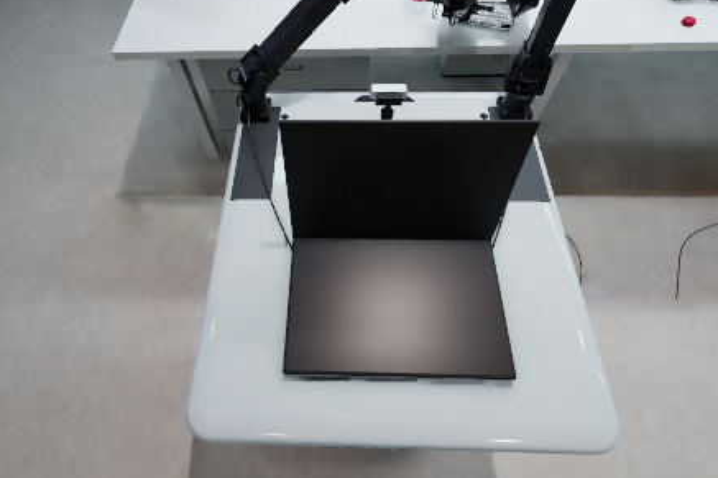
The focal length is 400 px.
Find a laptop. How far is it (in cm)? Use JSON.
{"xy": [383, 237], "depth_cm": 76.4}
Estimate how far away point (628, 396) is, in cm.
133.5
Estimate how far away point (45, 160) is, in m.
1.93
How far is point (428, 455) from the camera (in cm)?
127.8
